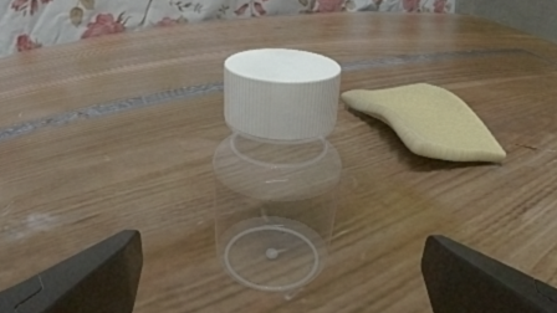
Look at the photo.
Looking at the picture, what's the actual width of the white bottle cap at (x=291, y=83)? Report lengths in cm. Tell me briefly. 3.5 centimeters wide.
